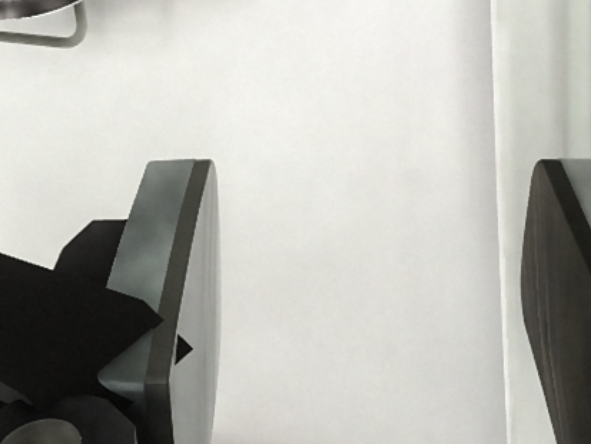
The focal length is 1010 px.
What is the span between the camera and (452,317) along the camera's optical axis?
9.81 inches

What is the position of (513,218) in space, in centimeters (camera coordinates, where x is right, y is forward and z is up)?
(4.2, 19.5, 0.1)

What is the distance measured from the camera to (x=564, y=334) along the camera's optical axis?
8.9cm

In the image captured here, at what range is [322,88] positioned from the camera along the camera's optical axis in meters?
0.231

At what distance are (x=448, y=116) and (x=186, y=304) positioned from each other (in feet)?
0.491

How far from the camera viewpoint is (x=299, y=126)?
0.238 metres

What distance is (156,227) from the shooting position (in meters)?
0.089

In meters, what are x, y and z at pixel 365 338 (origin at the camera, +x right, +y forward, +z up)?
(0.018, 0.262, -0.030)

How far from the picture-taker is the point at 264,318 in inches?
10.64

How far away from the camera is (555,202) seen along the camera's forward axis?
94mm

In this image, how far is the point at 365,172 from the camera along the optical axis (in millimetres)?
238

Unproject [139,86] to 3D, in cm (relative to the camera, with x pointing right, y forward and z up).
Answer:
(-3.8, 24.9, 3.4)

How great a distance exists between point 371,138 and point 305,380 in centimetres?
7.6

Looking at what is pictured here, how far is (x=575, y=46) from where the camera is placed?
0.184 meters
